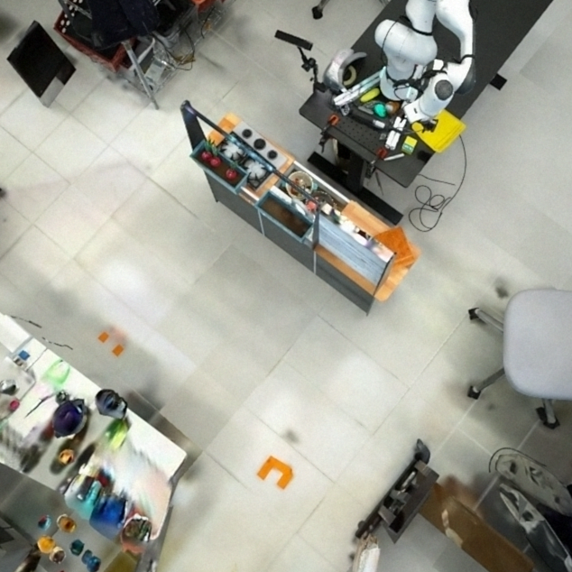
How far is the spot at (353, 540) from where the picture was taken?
3.36 m

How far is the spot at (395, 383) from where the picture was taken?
3.52 m

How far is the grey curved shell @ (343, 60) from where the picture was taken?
3.03 m

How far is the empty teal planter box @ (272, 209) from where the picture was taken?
3.01 m

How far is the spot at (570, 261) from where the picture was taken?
3.62 m

